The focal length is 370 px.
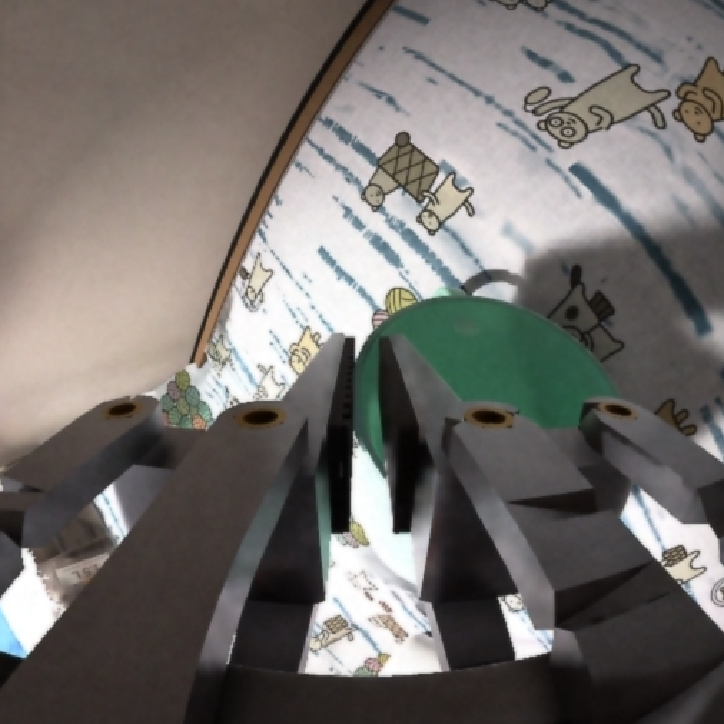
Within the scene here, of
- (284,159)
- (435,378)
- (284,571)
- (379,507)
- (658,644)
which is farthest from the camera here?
(284,159)

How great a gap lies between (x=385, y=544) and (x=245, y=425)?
0.09m

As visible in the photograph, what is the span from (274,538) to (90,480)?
2.1 centimetres

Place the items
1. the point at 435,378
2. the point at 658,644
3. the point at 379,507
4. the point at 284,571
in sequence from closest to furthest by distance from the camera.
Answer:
the point at 658,644 < the point at 284,571 < the point at 435,378 < the point at 379,507

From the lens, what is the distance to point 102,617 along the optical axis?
13 millimetres

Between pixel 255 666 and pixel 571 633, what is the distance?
0.124 ft

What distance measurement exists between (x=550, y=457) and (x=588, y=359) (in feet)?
0.33

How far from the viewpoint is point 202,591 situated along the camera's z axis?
0.64 inches

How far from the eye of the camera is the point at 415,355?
0.277 ft

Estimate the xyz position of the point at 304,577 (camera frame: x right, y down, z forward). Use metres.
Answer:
(-0.007, 0.027, 0.040)

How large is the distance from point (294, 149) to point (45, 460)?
0.739ft

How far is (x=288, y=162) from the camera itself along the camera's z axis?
0.21 metres

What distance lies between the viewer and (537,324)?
12.3cm

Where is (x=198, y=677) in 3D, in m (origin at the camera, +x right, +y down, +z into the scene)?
(-0.008, 0.015, 0.011)

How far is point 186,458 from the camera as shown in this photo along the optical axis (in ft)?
0.10

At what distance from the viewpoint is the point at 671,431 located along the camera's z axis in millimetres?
33

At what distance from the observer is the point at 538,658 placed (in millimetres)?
15

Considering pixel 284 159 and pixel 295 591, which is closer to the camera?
pixel 295 591

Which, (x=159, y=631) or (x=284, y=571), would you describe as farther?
(x=284, y=571)

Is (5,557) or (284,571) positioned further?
(284,571)

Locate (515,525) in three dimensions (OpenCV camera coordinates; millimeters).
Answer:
(11, 11, 22)

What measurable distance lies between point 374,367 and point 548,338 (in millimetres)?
66

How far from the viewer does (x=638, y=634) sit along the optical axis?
0.01 metres
